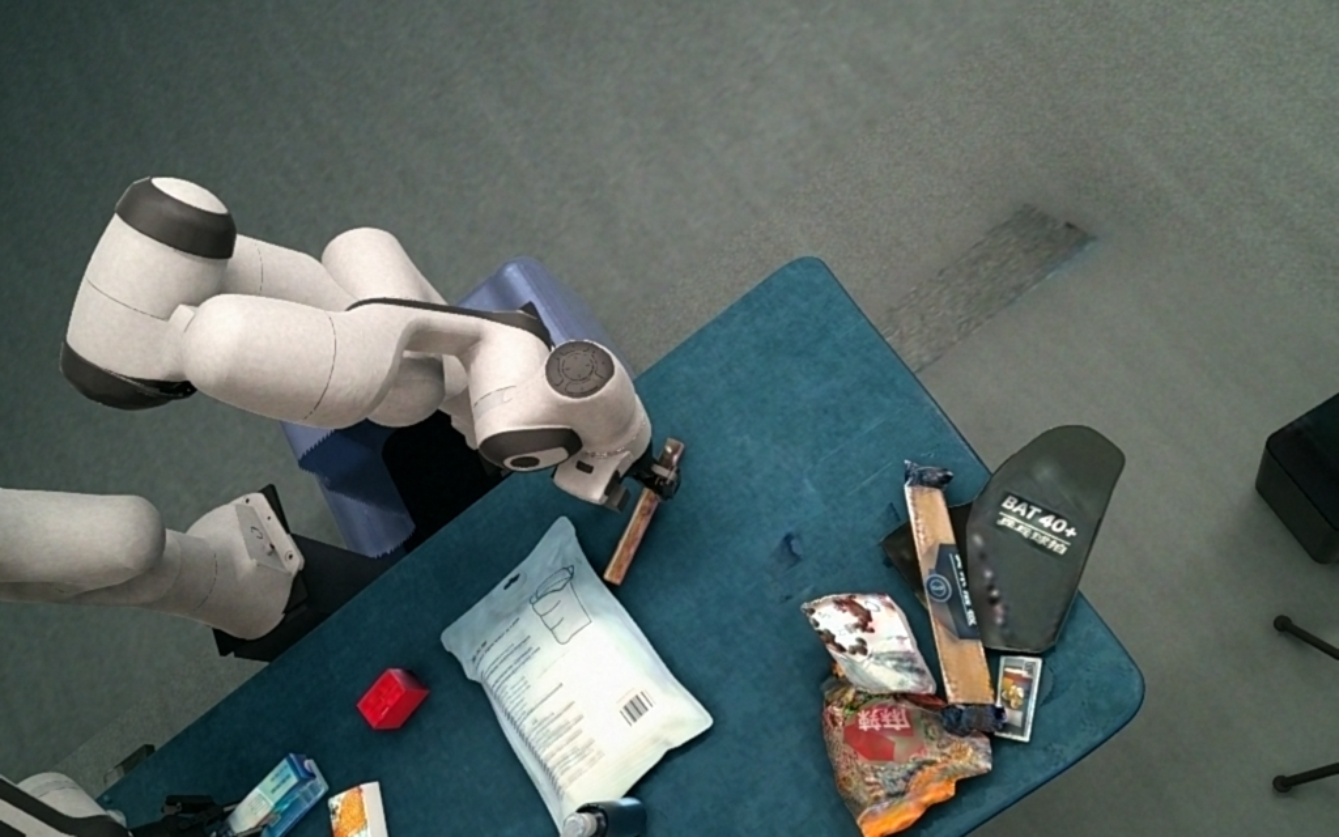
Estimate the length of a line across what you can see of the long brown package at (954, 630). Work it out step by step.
Real size ~ 30.3 cm
Edges: (917, 464), (977, 730)
Apparent size = sqrt((977 - 917)**2 + (730 - 464)**2) = 273 px
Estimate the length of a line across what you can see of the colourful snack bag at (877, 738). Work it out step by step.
Real size ~ 14.1 cm
Edges: (834, 769), (937, 698)
Apparent size = sqrt((937 - 834)**2 + (769 - 698)**2) = 125 px
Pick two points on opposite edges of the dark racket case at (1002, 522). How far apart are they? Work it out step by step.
Real size ~ 15.6 cm
Edges: (956, 505), (1089, 556)
Apparent size = sqrt((1089 - 956)**2 + (556 - 505)**2) = 142 px
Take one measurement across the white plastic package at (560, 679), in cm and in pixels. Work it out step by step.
Real size ~ 22.0 cm
Edges: (499, 723), (635, 625)
Apparent size = sqrt((635 - 499)**2 + (723 - 625)**2) = 168 px
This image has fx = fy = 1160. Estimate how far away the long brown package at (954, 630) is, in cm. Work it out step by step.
Distance = focal length * real size / apparent size = 1160 * 30.3 / 273 = 128.7 cm
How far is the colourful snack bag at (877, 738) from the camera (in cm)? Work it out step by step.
Distance = focal length * real size / apparent size = 1160 * 14.1 / 125 = 130.8 cm
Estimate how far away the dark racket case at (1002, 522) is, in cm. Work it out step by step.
Distance = focal length * real size / apparent size = 1160 * 15.6 / 142 = 127.4 cm
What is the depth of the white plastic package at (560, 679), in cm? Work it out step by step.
Distance = focal length * real size / apparent size = 1160 * 22.0 / 168 = 151.9 cm
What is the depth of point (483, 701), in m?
1.54
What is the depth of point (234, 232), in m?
1.05
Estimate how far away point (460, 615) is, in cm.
159.4
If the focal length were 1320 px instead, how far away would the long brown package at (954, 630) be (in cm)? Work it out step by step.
Distance = focal length * real size / apparent size = 1320 * 30.3 / 273 = 146.5 cm
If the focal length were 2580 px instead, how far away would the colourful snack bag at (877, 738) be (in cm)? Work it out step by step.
Distance = focal length * real size / apparent size = 2580 * 14.1 / 125 = 291.0 cm
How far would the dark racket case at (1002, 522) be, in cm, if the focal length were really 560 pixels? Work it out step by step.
Distance = focal length * real size / apparent size = 560 * 15.6 / 142 = 61.5 cm
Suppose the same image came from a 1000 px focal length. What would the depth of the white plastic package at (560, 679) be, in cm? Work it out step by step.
Distance = focal length * real size / apparent size = 1000 * 22.0 / 168 = 131.0 cm
